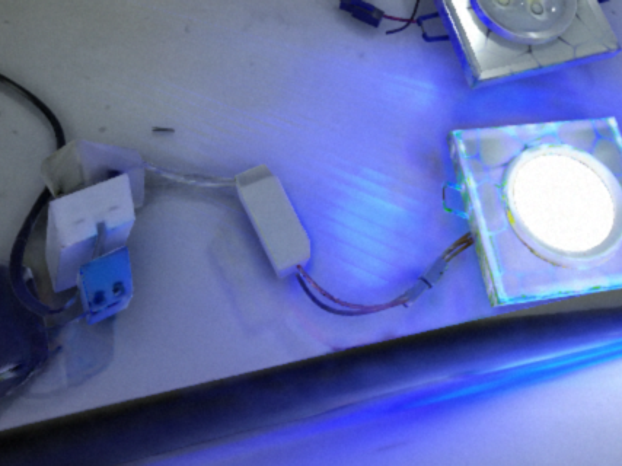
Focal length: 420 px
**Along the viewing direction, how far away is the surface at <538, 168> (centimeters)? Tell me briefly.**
Maybe 18.6cm.

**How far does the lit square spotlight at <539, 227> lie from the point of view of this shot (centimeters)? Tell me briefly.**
About 17.7cm from the camera.

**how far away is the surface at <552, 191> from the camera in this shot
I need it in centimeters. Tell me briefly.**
Close to 18.3cm.

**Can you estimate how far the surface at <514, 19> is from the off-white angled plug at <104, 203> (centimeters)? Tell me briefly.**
It's about 20.4cm.

